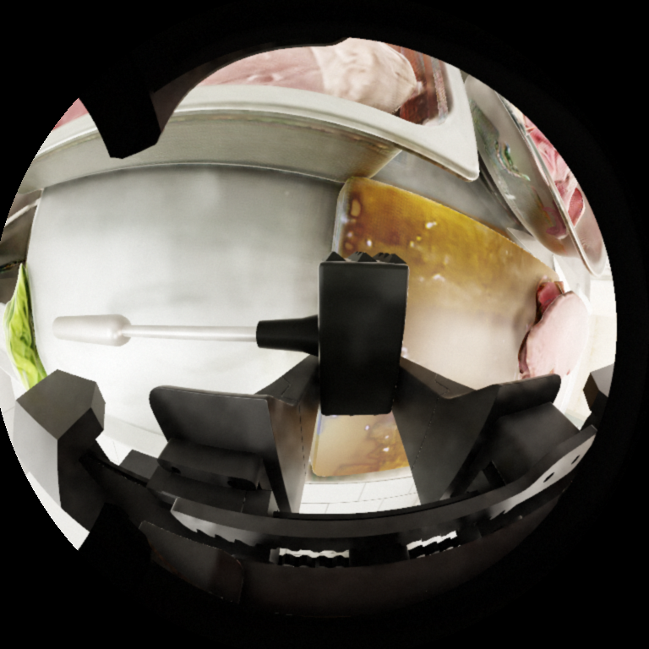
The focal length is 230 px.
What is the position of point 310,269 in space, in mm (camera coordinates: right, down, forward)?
(-10, -41, 169)

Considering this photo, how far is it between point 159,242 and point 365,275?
169mm

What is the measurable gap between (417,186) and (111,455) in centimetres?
201.9

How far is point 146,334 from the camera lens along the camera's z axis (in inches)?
3.64

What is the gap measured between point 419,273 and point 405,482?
176.9 centimetres

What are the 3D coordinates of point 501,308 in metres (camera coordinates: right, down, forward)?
(0.176, -0.015, 0.182)

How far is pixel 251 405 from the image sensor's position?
0.121ft

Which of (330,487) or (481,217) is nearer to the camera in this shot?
(481,217)

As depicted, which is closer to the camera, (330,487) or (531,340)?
(531,340)

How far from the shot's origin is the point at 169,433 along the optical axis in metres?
0.041

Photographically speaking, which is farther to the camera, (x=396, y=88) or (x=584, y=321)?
(x=584, y=321)

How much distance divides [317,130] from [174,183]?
12.9cm

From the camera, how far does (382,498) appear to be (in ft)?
4.367

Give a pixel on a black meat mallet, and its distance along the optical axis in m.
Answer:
(366, 324), 0.075 m

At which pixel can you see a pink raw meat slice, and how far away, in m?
[568, 324], 0.164 m

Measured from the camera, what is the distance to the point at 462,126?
0.073 meters

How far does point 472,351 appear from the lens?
0.179 metres

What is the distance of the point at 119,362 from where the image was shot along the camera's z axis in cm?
14.7

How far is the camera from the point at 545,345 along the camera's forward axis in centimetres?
16.7
